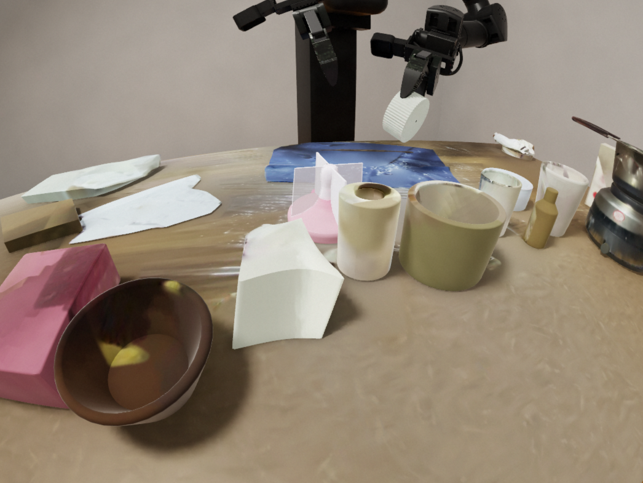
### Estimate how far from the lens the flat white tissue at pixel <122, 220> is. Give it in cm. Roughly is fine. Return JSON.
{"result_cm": 36}

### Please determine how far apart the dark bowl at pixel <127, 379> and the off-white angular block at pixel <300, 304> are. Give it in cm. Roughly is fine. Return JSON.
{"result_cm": 14}

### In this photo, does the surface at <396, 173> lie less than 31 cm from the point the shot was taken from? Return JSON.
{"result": false}

